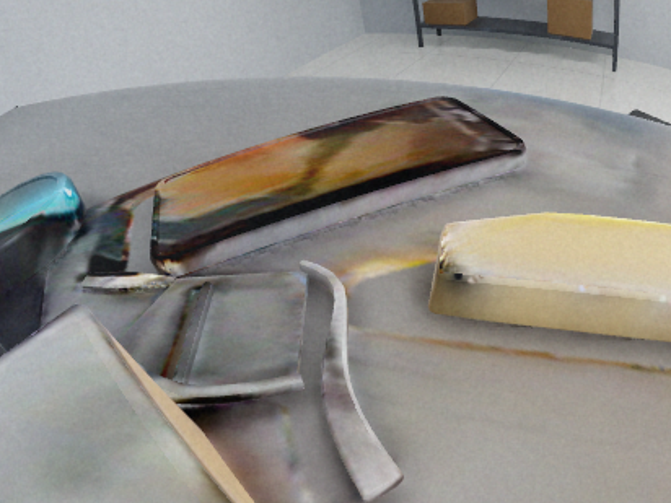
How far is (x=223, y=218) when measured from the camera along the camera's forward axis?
165mm

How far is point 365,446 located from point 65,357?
63mm

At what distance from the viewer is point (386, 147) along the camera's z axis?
0.615 ft

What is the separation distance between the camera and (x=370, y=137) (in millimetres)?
198

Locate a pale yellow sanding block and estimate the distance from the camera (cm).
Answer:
(626, 285), 9.5 cm

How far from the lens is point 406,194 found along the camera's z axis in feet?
0.537

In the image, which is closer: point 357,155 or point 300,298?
point 300,298

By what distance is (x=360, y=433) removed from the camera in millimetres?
91

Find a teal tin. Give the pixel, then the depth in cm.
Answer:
(28,207), 19.0 cm

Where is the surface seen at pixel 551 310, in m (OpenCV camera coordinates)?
(0.057, 0.014, 0.107)

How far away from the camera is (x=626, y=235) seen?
0.103 metres

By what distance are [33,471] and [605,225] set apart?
135 millimetres

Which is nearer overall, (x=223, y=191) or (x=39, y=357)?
(x=39, y=357)

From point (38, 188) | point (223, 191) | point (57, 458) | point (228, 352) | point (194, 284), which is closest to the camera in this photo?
point (57, 458)

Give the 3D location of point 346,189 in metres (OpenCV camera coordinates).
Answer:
(0.004, -0.023, 0.166)

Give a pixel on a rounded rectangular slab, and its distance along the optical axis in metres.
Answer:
[368,152], 0.187 metres

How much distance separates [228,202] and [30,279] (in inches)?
4.18

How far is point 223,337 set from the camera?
4.97 inches

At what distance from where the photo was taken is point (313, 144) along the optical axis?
202mm

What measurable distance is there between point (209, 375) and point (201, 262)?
1.98 inches
